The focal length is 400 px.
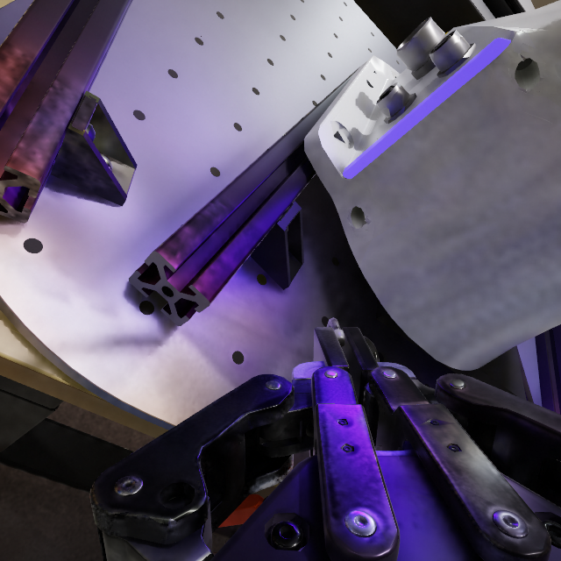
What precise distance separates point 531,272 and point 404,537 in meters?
0.120

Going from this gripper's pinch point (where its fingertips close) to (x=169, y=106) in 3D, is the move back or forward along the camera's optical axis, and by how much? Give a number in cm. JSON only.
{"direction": "forward", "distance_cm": 2.2}

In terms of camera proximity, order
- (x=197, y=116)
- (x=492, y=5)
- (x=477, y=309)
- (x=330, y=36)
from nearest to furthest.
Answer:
(x=477, y=309)
(x=197, y=116)
(x=330, y=36)
(x=492, y=5)

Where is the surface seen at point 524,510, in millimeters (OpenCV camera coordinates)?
(43, 41, 71)

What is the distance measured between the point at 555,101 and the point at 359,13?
1.192 feet

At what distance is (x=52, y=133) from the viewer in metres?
0.120

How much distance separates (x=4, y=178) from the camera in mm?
113

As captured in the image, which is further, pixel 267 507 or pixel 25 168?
pixel 25 168

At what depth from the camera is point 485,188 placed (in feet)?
0.495

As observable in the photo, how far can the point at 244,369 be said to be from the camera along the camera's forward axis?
160mm

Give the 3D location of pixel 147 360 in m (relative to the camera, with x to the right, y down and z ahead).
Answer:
(-0.045, 0.027, 0.137)

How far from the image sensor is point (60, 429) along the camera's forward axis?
693 millimetres

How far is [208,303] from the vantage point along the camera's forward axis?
5.22 inches

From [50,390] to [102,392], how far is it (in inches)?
0.92

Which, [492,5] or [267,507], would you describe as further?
[492,5]

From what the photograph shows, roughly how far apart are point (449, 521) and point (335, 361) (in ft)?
0.209

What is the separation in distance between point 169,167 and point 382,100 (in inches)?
4.17

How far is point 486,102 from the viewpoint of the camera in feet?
0.480

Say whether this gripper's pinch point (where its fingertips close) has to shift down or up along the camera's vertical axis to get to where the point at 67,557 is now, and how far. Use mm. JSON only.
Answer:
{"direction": "down", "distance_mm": 435}

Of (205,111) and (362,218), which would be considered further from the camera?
(205,111)

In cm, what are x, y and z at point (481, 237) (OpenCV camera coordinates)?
(7.7, -1.7, 15.5)

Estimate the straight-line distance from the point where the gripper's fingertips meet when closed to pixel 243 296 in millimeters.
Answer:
46

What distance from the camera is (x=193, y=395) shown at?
0.465 ft

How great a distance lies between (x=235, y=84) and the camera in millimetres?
233

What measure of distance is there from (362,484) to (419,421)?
0.027 meters

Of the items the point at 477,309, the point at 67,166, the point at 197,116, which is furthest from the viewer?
the point at 197,116

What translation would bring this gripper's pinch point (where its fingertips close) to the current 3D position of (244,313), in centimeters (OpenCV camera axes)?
(-3.8, -1.7, 0.0)
